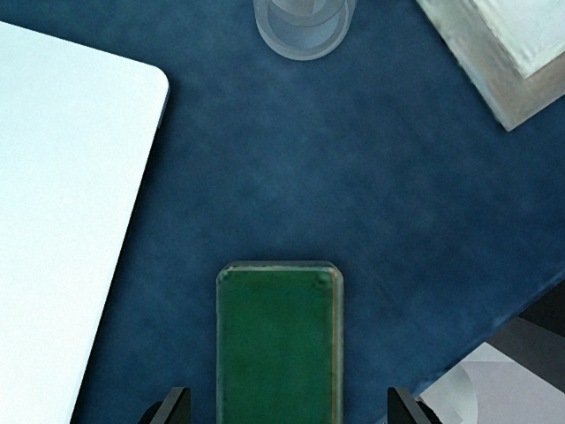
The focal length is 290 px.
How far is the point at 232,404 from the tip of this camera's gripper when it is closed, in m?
0.054

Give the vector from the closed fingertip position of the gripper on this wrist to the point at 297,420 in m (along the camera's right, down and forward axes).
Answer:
(0.006, 0.036, 0.035)

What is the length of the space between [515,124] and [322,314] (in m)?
0.169

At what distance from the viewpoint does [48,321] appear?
0.171m

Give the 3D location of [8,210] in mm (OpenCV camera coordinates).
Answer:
(-163, -1, 171)

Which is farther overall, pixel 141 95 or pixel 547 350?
pixel 547 350

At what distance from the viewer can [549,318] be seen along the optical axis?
0.294 m

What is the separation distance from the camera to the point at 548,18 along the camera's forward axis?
170mm

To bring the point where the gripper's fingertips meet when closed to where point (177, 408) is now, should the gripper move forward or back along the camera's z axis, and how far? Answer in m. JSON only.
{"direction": "back", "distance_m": 0.021}

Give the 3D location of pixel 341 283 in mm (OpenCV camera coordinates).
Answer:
(34, 41, 165)

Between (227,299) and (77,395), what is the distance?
11.3 centimetres

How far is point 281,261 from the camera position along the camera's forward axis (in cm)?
18.3

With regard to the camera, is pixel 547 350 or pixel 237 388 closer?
pixel 237 388

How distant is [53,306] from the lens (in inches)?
6.74

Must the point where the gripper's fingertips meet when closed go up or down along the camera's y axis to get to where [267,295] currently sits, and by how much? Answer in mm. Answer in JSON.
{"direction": "up", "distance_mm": 37}

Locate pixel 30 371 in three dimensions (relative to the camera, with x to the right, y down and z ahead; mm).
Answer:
(-151, 95, 171)

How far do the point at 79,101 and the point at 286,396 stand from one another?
0.212 m

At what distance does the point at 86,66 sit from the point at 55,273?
0.125 m

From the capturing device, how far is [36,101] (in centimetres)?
17.1

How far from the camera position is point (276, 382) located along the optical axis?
16.5cm

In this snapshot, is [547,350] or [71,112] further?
[547,350]

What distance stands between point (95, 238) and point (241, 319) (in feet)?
0.326

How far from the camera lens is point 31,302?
0.171m

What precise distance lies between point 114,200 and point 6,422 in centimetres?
14.7

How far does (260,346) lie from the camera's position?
6.51 inches
